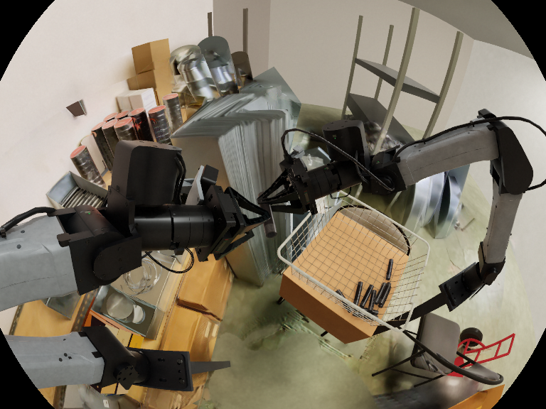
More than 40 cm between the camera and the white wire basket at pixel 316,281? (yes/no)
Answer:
Yes.
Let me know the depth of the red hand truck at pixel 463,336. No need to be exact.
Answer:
The depth of the red hand truck at pixel 463,336 is 91 cm.
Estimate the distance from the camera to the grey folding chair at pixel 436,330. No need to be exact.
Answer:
Relative to the camera, the grey folding chair at pixel 436,330 sits at a depth of 78 cm.
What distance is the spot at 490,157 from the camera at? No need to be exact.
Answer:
The spot at 490,157 sits 18 cm from the camera.
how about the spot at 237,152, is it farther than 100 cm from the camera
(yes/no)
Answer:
No.
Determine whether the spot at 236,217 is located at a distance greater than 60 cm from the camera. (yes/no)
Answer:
No.
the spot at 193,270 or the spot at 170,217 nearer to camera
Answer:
Between the spot at 193,270 and the spot at 170,217, the lens is nearest to the spot at 170,217.
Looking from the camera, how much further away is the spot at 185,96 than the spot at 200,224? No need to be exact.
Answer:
Behind the spot at 200,224, at a greater camera distance, sits the spot at 185,96, by 52 cm.
